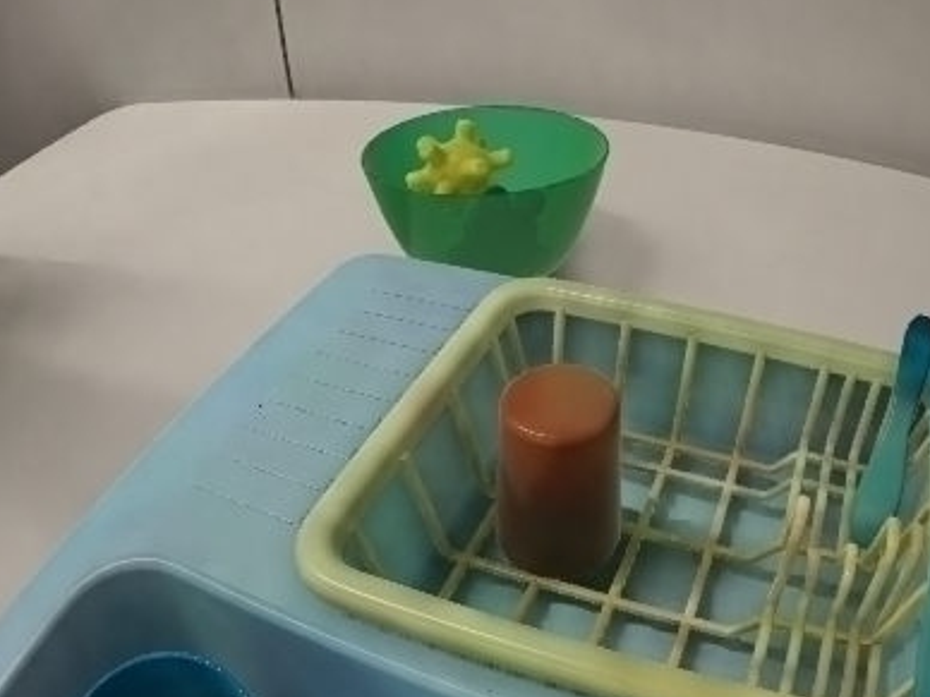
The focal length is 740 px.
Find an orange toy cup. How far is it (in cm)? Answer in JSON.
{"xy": [552, 516], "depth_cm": 21.2}
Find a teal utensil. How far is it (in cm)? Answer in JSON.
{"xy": [871, 516], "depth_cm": 21.6}
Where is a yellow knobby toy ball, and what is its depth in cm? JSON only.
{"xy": [454, 168], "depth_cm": 44.2}
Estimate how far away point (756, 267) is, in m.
0.48
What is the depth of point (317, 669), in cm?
17.7
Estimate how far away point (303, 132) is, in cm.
68.8
